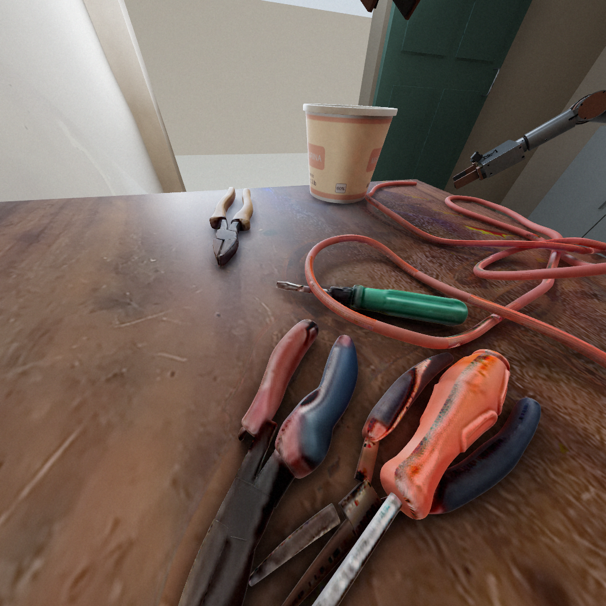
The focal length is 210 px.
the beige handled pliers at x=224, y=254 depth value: 8.1 inches
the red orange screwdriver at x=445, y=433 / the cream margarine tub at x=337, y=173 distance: 13.4 inches
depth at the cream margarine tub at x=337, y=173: 12.6 inches
